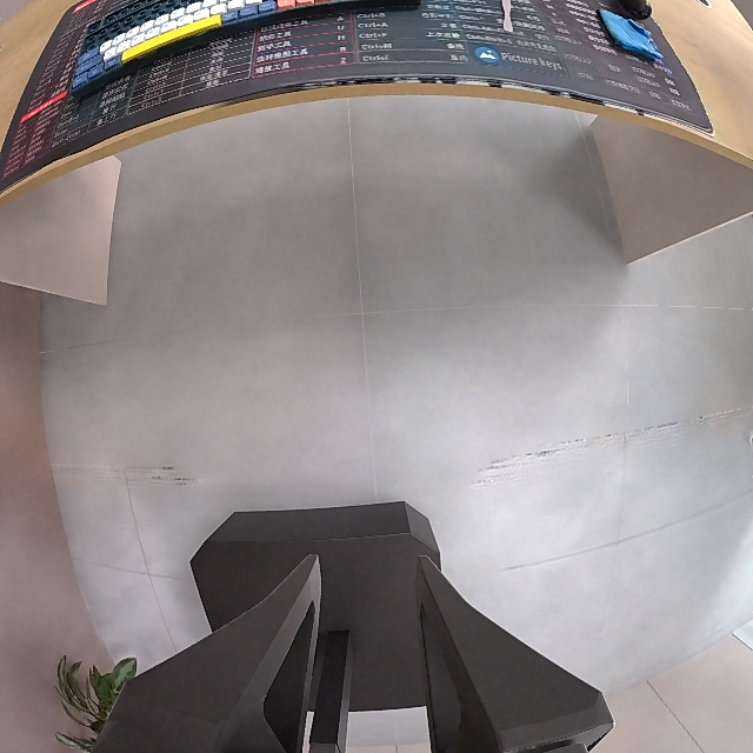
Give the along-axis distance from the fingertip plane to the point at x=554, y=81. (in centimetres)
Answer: 23.0 centimetres
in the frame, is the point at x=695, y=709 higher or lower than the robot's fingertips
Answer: lower
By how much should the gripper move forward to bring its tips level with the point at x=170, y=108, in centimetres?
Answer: 22.3 centimetres
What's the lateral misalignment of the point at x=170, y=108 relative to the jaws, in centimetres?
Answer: left 19.0 centimetres
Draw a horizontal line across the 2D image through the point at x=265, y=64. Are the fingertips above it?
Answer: no
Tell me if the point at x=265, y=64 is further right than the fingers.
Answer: no
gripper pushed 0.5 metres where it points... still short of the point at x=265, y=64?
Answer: no
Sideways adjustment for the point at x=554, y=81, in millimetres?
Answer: right 171 millimetres
